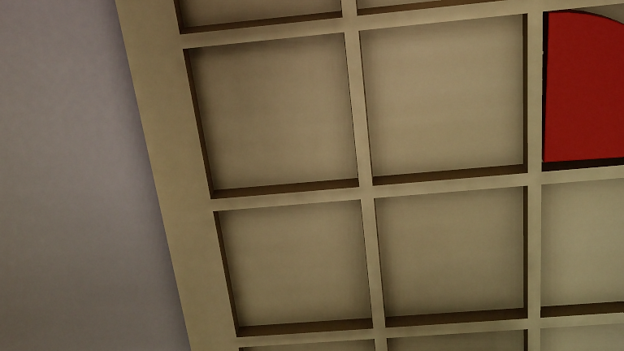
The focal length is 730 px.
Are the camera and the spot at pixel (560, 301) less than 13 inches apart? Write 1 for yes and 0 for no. 1
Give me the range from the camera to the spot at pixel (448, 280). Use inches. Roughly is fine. 5 inches.
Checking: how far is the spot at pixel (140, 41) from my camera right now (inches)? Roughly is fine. 5 inches.
